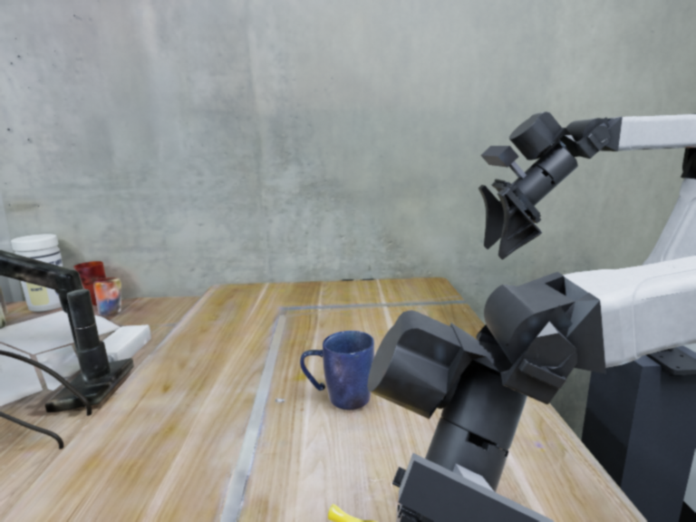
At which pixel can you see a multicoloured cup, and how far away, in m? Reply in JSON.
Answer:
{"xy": [108, 306], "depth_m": 1.182}

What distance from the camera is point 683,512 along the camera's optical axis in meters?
1.408

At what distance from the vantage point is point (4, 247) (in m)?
1.286

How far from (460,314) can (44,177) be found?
1253mm

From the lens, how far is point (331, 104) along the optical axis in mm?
1200

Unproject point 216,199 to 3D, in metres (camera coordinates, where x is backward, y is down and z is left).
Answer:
(-1.263, -0.185, 0.398)

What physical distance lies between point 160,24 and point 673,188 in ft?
5.154

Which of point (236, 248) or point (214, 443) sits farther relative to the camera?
point (236, 248)

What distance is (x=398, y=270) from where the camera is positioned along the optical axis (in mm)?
1330

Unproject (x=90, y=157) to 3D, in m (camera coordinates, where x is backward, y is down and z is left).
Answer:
(-1.225, -0.304, 0.756)

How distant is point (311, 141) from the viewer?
122.5 cm

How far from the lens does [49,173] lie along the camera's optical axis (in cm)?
123.5

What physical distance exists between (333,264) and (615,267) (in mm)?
903

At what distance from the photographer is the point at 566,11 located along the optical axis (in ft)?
3.772

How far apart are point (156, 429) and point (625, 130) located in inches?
35.39

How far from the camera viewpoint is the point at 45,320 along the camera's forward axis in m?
1.160

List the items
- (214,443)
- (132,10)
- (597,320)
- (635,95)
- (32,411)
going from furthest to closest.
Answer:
1. (635,95)
2. (132,10)
3. (32,411)
4. (214,443)
5. (597,320)

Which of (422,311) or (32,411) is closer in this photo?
(32,411)
